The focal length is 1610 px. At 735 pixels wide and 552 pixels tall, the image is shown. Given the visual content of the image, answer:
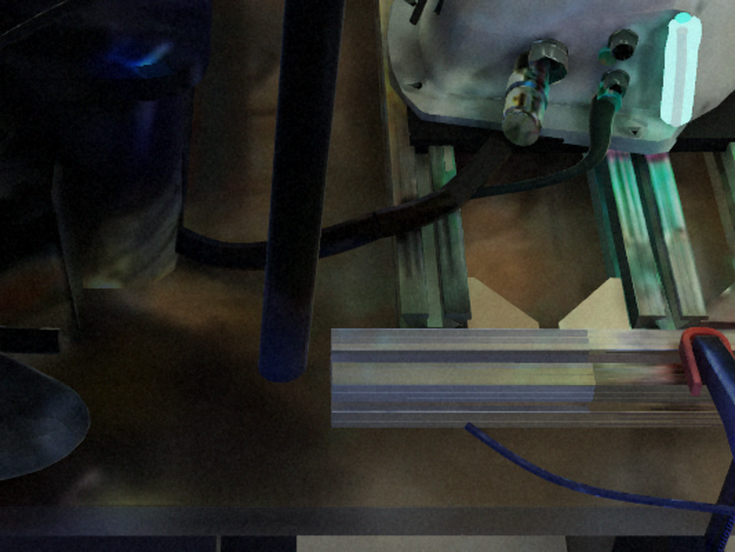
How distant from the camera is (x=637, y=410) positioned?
853 millimetres

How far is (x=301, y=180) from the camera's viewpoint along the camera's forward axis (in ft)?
2.481

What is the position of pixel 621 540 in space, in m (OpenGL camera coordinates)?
(0.207, -0.216, -1.318)

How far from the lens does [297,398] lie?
0.867m

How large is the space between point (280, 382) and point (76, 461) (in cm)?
11.7

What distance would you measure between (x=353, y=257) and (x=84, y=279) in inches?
6.09

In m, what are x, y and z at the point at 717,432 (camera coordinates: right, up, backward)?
(0.188, -0.084, -0.864)

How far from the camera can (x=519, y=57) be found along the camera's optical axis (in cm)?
92.5

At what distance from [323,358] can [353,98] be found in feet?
0.694

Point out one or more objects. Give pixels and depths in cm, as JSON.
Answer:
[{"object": "thick cord", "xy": [487, 162], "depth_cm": 90.1}]

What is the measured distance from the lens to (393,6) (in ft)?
3.312

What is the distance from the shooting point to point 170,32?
0.760 m

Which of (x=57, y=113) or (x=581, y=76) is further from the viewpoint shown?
(x=581, y=76)

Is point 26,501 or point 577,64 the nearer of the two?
point 26,501

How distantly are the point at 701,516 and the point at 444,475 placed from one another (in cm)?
13.5

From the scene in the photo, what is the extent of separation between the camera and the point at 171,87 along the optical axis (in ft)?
2.468

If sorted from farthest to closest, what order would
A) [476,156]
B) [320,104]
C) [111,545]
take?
[111,545] → [476,156] → [320,104]

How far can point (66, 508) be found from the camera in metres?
0.816
